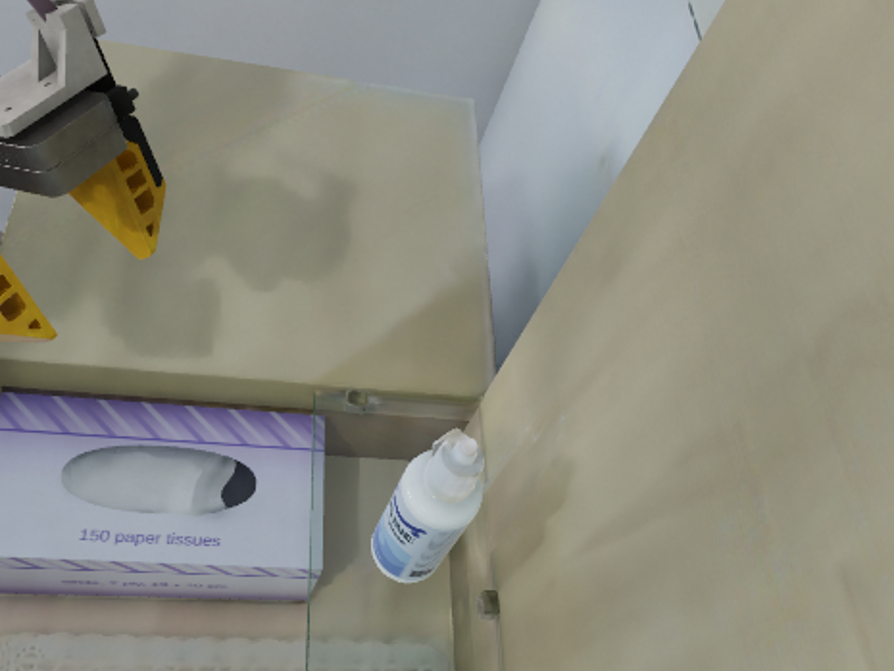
Query: Please, the length of the paper tissue box seen at x=124, y=473 (centimeters)?
Result: about 10.1 centimetres
Query: What's the range from the camera to the white solution bottle seen at x=422, y=533 (centimeters)?
Result: about 45.7 centimetres
Query: If I'm looking through this camera, how far away is the paper tissue box seen at x=124, y=473 (centimeters)?
Result: about 55.2 centimetres
